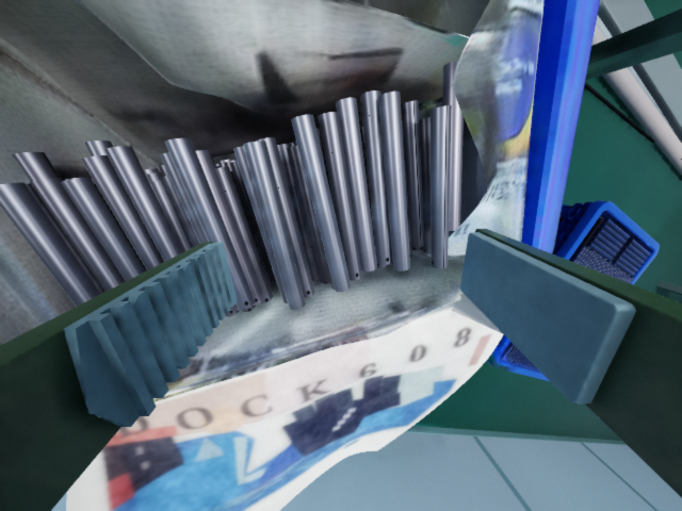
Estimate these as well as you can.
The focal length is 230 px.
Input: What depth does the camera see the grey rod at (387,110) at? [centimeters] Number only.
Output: 16.4
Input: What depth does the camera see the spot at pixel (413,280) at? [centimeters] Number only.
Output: 22.6
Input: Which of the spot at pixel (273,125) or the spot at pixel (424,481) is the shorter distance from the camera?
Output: spot at pixel (273,125)
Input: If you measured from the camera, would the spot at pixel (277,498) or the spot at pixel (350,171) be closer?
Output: spot at pixel (350,171)
